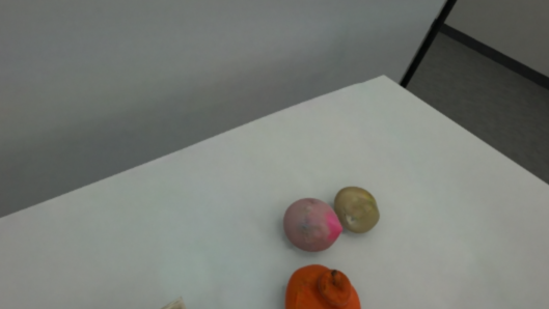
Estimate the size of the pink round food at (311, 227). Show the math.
Actual size ~ 7.1 cm
Endpoints: (298, 200), (323, 250)
Apparent size = sqrt((323 - 298)**2 + (250 - 200)**2) = 56 px
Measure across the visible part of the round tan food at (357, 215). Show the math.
Actual size ~ 6.5 cm
Endpoints: (357, 186), (357, 233)
Apparent size = 233 - 186 = 47 px
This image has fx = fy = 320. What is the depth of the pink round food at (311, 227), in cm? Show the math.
Distance from the camera = focal length * actual size / apparent size = 320 * 7.1 / 56 = 40.6 cm
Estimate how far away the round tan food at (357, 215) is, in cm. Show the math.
Distance from the camera = focal length * actual size / apparent size = 320 * 6.5 / 47 = 44.3 cm
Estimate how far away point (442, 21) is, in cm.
114.5
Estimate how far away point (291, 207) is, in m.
0.427
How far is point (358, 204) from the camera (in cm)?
44.7
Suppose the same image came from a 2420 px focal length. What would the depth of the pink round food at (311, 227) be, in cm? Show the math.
Distance from the camera = focal length * actual size / apparent size = 2420 * 7.1 / 56 = 306.8 cm
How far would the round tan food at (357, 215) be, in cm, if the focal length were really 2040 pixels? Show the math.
Distance from the camera = focal length * actual size / apparent size = 2040 * 6.5 / 47 = 282.1 cm
